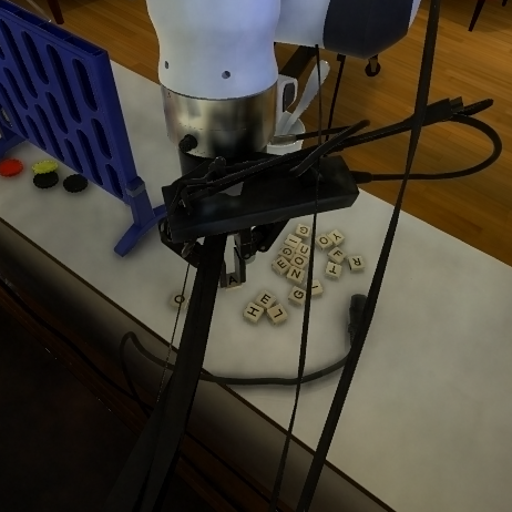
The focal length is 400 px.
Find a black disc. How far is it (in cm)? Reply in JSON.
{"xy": [78, 184], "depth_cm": 56.8}
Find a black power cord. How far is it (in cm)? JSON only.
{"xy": [145, 355], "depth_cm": 44.2}
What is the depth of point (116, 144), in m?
0.416
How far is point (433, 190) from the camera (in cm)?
154.3
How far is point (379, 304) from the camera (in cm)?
50.3
